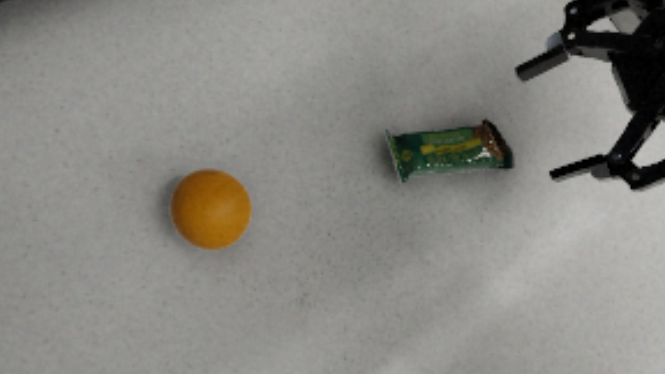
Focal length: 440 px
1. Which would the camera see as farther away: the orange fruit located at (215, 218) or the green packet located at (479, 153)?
Of the pair the orange fruit located at (215, 218) and the green packet located at (479, 153), the one farther out is the green packet.
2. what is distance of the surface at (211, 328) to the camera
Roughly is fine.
The distance from the camera to the surface at (211, 328) is 32 centimeters.
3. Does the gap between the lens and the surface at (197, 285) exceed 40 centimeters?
no
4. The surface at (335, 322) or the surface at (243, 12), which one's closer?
In the comparison between the surface at (243, 12) and the surface at (335, 322), the closer to the camera is the surface at (335, 322).
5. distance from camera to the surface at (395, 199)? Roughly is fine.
The surface at (395, 199) is at a depth of 41 centimeters.
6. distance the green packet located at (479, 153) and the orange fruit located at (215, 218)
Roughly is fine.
A string stretched from the green packet located at (479, 153) to the orange fruit located at (215, 218) would measure 25 centimeters.
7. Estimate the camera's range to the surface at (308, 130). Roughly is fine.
The depth of the surface at (308, 130) is 41 centimeters.
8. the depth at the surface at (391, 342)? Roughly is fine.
The camera sees the surface at (391, 342) at a depth of 36 centimeters.
